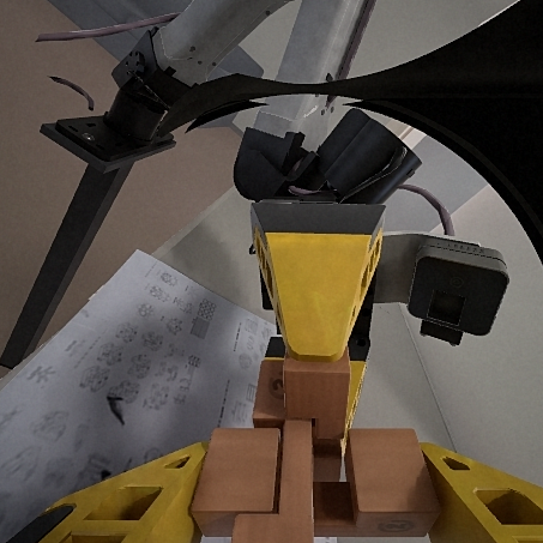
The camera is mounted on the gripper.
I need to know: is the spot at column 284, row 299 over 15cm from the camera? (yes/no)
No
checking depth order, the spot at column 540, row 70 or the spot at column 301, row 222 nearer the camera?
The spot at column 540, row 70
Does the spot at column 197, row 312 fall at a range of less than 20cm from the camera? (yes/no)
No
Estimate how far from the lens the spot at column 351, row 492 is.
Approximately 7.9cm
Camera distance of the spot at column 186, row 500?
Approximately 7.7cm
Taking 30cm as the threshold, is the spot at column 54, row 243 beyond it from the camera? (yes/no)
Yes
Q: distance between the spot at column 301, row 222 and the spot at column 186, row 500?
Approximately 8.2cm
What is the distance between the spot at column 351, row 492 and the spot at column 284, row 299, measured point to point?
Approximately 5.6cm
